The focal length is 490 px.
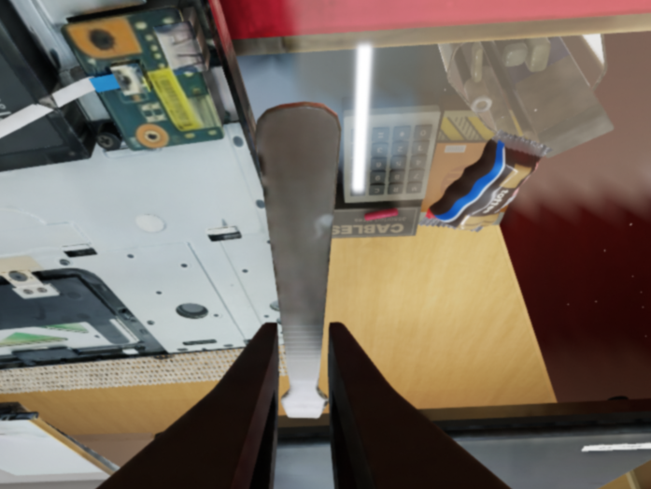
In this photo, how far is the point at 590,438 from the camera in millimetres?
316

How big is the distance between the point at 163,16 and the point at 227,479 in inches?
3.65

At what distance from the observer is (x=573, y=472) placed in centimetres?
39.2

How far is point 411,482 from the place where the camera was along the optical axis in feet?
0.178

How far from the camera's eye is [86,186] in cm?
15.3

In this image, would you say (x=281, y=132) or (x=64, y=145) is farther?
(x=64, y=145)

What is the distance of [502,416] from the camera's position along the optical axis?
1.047 ft

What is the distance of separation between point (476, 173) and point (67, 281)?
6.37 inches

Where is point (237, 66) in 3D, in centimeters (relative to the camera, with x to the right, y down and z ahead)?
(-2.3, -4.6, 12.7)

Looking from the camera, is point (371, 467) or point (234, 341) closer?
point (371, 467)

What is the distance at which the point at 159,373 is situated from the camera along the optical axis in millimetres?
287

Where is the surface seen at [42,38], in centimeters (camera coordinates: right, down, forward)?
(-6.5, -4.7, 11.0)

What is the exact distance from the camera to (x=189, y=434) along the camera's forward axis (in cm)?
6.3

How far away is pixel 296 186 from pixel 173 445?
0.123 ft

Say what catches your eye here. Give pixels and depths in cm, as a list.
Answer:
- brown candy wrapper (507, 160): 15.4 cm
- laptop bottom cover (36, 463): 43.4 cm
- flat white ribbon cable (16, 118): 11.7 cm
- metal pry spudger (301, 171): 6.7 cm

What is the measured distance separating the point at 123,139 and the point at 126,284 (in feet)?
0.287

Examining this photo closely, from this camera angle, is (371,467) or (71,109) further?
(71,109)

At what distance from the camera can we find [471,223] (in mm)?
173
